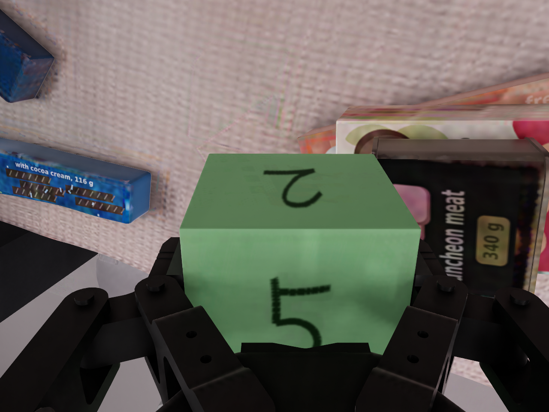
### What's the straight distance from the point at <513, 95> over to the blue long cookie package at pixel <129, 192>?
(A) 0.33 meters
(B) 0.21 meters
A

### The blue long cookie package at pixel <129, 192> — depth?
(A) 0.16 meters
(B) 0.27 meters
(C) 0.45 meters
(D) 0.10 meters
C

### How far away from the viewer does the point at <275, 335> sit?
(A) 0.15 meters
(B) 0.02 meters
(C) 0.08 meters
(D) 0.04 meters
A

### depth from camera for the point at <211, 225>
(A) 0.08 meters
(B) 0.14 meters
B

### What's the depth to the point at <386, 193>?
(A) 0.09 meters
(B) 0.29 meters
(C) 0.16 meters
C

### In this picture, how far from the camera is the point at <216, 398>?
(A) 0.14 meters
(B) 0.05 meters
(C) 0.09 meters
C

### What's the camera's distance to the point at <197, 349>?
(A) 0.10 meters
(B) 0.22 meters
A

### How far away from the viewer does the point at <513, 95> sit?
(A) 0.31 meters
(B) 0.07 meters
(C) 0.14 meters
(D) 0.68 meters
A

